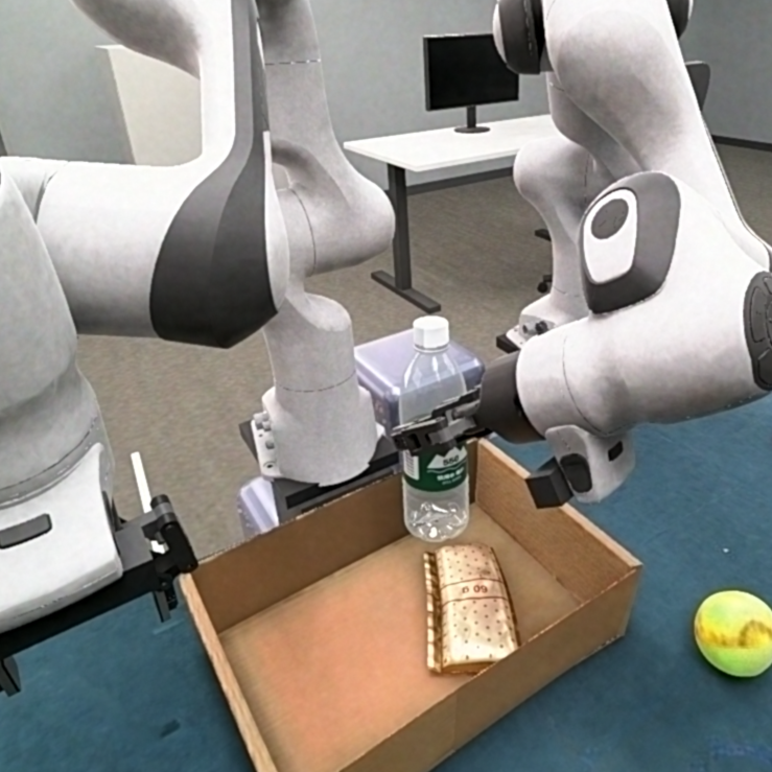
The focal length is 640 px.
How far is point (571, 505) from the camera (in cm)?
84.3
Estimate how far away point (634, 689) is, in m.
0.613
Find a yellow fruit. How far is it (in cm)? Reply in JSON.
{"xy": [720, 623], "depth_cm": 60.3}
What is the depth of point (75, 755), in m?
0.571
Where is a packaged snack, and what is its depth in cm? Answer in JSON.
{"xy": [455, 646], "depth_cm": 62.7}
